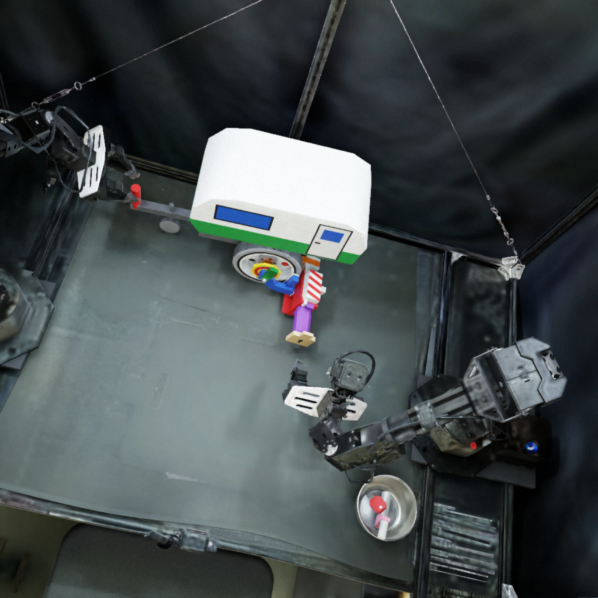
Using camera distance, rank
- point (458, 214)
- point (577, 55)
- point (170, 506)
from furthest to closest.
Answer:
point (458, 214), point (170, 506), point (577, 55)

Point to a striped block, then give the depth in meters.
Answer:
(315, 285), 1.276 meters

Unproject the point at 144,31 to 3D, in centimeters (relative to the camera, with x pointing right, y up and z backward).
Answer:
(-27.1, 46.9, -108.7)

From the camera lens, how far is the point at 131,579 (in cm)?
120.3

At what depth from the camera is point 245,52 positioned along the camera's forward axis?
1.092 m

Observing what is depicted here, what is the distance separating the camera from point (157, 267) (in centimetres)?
131.1

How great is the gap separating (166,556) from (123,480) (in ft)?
0.736

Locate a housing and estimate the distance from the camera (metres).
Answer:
[302,320], 1.260 metres

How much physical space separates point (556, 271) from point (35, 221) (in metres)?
1.106

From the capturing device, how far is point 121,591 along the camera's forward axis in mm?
1190

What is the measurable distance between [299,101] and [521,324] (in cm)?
75.1

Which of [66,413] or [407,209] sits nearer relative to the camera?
[66,413]

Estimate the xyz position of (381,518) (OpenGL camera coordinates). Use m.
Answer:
(0.150, -0.402, -1.139)

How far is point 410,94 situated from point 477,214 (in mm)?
377

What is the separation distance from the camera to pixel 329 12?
0.963m

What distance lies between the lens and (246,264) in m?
1.315

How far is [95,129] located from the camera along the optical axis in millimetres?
1175

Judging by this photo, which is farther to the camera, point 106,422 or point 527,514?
point 527,514

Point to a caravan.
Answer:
[326,204]

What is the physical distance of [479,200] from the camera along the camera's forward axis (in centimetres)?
133.3
